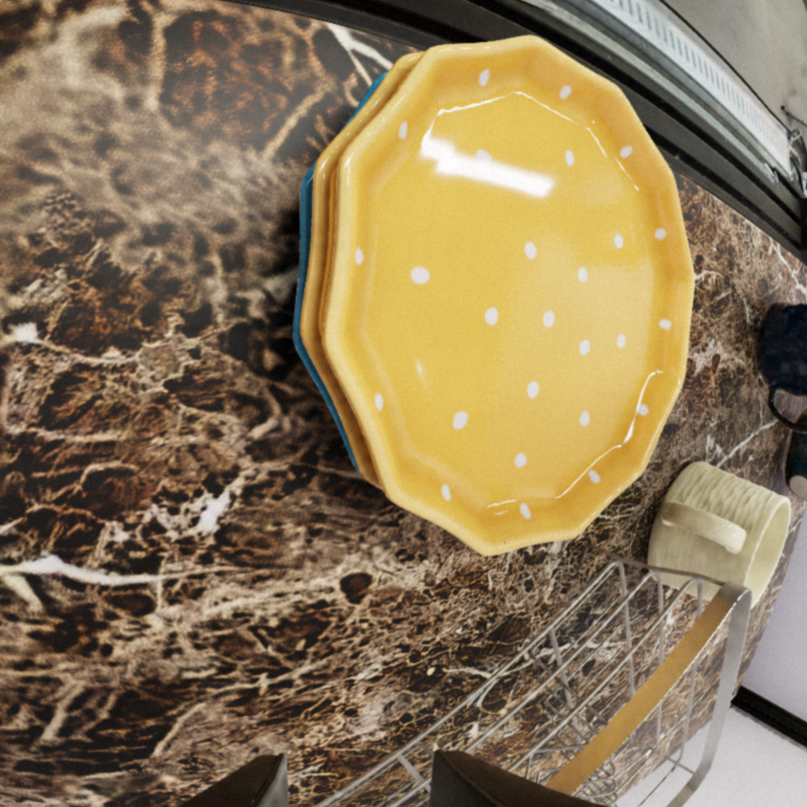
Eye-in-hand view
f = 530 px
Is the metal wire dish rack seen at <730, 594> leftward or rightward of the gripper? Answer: right
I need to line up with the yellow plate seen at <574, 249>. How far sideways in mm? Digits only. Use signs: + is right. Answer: +93
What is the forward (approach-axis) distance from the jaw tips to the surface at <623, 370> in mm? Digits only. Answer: 139
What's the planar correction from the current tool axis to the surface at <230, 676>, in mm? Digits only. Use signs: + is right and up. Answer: -51, -49
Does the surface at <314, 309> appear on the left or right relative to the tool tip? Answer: left
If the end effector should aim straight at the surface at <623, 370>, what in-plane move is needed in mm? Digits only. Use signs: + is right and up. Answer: +130, +88
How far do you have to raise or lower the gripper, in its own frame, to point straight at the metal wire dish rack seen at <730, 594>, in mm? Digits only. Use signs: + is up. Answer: -21
